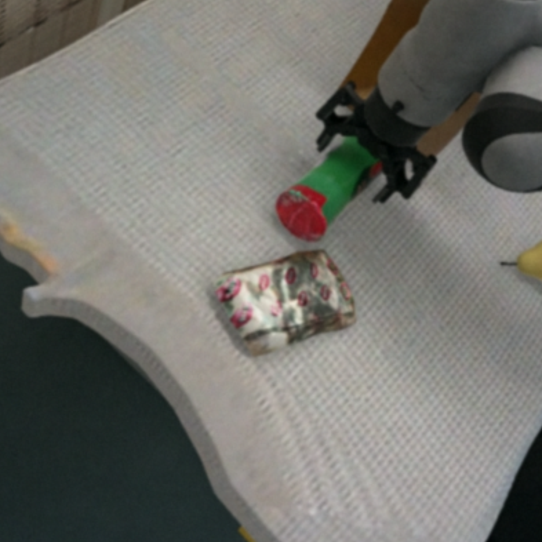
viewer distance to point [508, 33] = 673 millimetres
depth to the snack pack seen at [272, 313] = 824 millimetres
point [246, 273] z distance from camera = 832 millimetres
